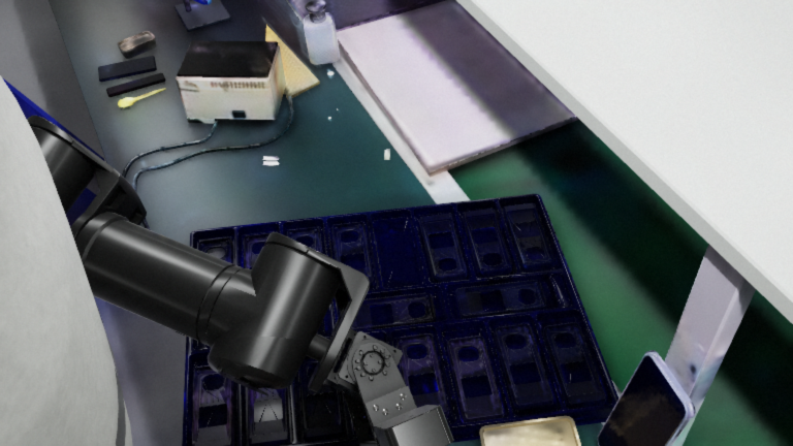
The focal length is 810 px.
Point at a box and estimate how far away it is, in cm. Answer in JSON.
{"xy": [261, 81], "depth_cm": 115.9}
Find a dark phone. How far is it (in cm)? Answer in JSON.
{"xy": [638, 415], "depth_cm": 76.9}
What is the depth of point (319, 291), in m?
0.697
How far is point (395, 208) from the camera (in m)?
1.092
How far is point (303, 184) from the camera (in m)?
1.131
